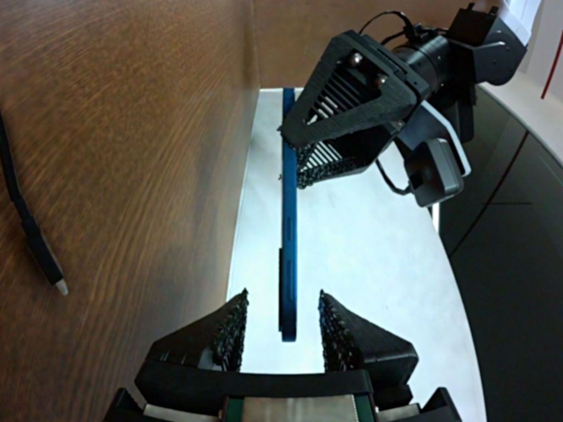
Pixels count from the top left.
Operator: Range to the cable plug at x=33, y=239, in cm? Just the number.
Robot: 5.4
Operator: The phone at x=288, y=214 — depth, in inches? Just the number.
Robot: 5.4
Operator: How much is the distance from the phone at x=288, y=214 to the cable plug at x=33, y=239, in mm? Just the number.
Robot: 115
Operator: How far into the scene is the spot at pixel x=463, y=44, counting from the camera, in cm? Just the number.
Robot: 16.8
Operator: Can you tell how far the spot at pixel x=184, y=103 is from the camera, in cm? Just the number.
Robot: 20.5
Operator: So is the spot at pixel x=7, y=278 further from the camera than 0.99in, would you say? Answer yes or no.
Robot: yes
